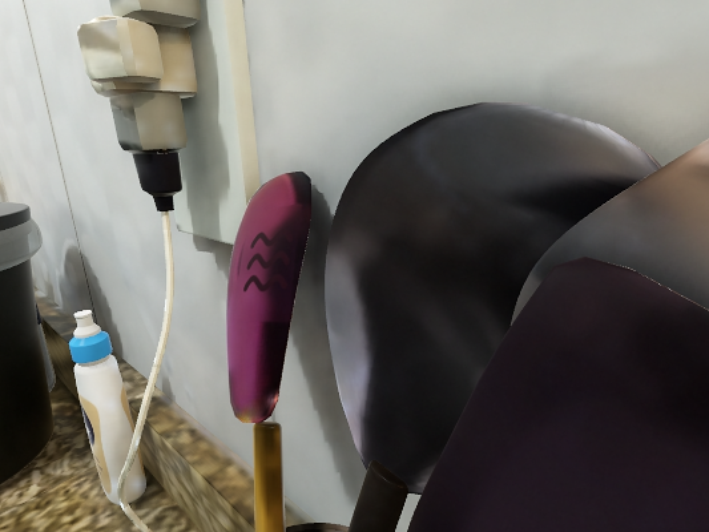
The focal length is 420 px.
Operator: Compare the depth of the magenta spatula at (x=252, y=325) and the wall plug adapter at (x=148, y=85); which is closer to the camera?
Robot: the magenta spatula
Operator: Of the spot at pixel (x=202, y=490) and the black plug at (x=156, y=166), which sits deeper in the scene?
Robot: the spot at pixel (x=202, y=490)
Operator: Which of the spot at pixel (x=378, y=459) and the spot at pixel (x=16, y=105) is at the front, depth-wise?
Robot: the spot at pixel (x=378, y=459)
Operator: For the spot at pixel (x=152, y=20) and the spot at pixel (x=615, y=176), how much farther from the camera is the first?
Robot: 91 millimetres
Operator: How much distance separates the camera from the spot at pixel (x=467, y=61)?
Robot: 121 millimetres
Operator: What's the depth of the spot at pixel (x=607, y=35) in this frame?
Robot: 96 millimetres
Operator: Give the 3D distance separating the magenta spatula at (x=252, y=325) and the black plug at (x=156, y=166).
Robot: 97 millimetres
